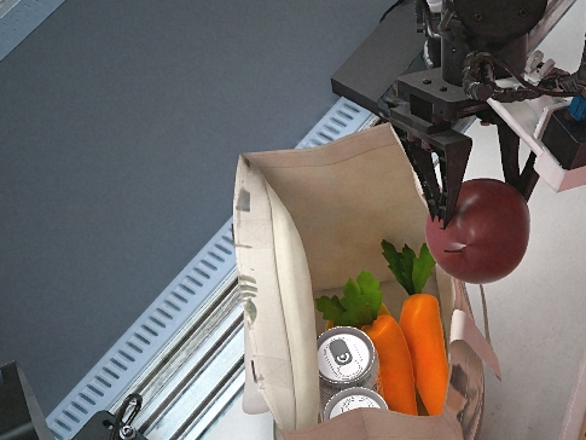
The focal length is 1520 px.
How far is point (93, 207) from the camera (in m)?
1.52
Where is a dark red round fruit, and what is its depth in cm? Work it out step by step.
Pixel: (492, 212)
Opposite edges: (442, 268), (521, 194)
Span in pixels = sqrt((521 - 442)^2 + (268 - 194)^2) = 108 px
Physical span ≈ 7.6 cm
Distance from the camera = focal length * physical span / span in pixels = 1520 * 7.6 / 108 = 107.0 cm
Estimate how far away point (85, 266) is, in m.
1.49
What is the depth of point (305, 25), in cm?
163.3
